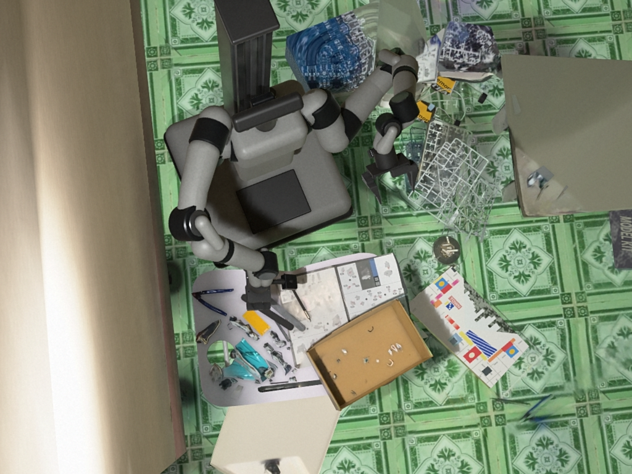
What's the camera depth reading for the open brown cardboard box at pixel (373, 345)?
2.8 m.

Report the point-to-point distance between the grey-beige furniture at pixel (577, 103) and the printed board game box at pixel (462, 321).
0.8 m.

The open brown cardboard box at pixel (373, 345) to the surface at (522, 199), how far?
0.6 m.

